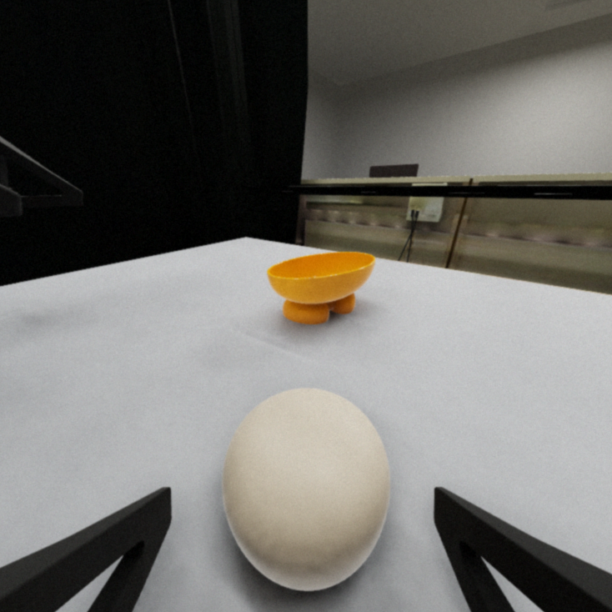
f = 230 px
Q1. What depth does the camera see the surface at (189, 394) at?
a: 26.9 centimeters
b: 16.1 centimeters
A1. b

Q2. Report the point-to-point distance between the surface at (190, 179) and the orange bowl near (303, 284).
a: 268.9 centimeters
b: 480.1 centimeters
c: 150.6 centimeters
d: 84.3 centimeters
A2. c

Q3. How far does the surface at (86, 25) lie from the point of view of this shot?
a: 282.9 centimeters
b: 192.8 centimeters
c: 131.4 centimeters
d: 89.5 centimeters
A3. d

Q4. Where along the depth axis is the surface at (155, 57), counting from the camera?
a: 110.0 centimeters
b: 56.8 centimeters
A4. a

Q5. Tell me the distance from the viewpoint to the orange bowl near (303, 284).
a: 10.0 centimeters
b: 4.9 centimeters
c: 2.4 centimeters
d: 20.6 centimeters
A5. d

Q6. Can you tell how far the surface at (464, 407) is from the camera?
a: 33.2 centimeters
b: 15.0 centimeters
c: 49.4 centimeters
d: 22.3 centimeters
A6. b

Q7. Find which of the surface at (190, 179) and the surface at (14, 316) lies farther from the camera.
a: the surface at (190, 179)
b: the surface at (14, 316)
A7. a

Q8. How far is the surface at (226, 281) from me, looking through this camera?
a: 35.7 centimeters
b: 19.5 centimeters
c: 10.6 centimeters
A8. a

